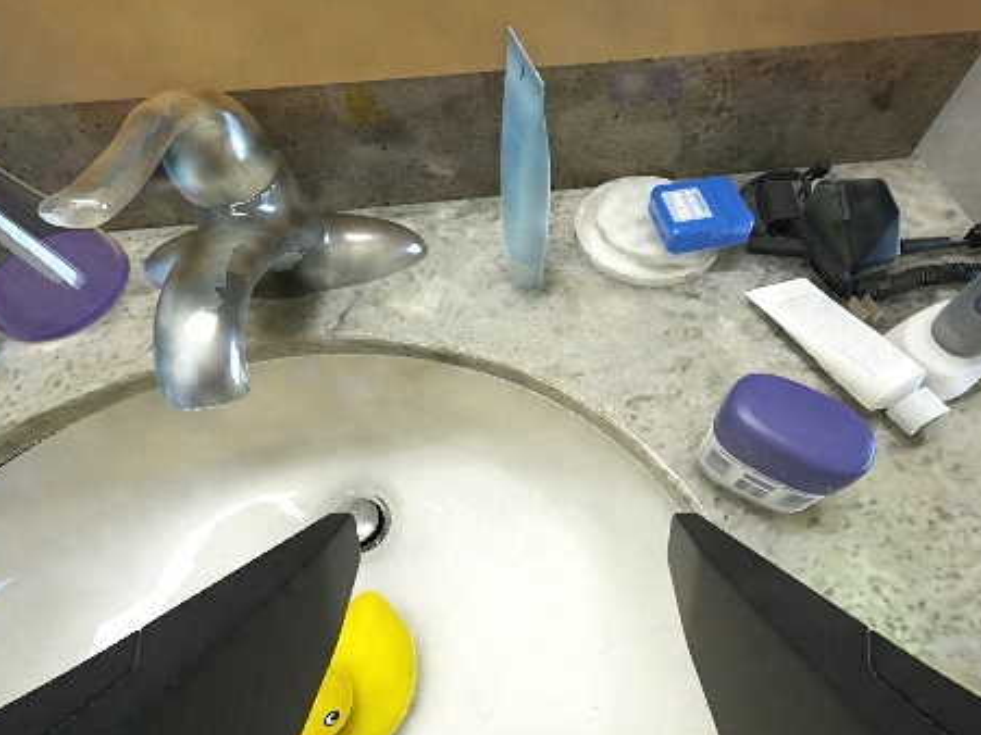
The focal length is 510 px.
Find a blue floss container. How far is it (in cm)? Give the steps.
Pixel: (675, 214)
Edges: (652, 222), (747, 207)
Apparent size = √((747 − 652)² + (222 − 207)²) = 96 px
Physical size ≈ 5.3 cm
Depth = focal length × physical size / apparent size = 510 × 5.3 / 96 = 28.2 cm
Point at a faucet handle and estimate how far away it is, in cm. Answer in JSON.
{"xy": [225, 138], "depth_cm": 22.4}
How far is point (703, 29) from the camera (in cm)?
27.1
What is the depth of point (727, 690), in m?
0.068
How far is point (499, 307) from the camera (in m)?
0.297
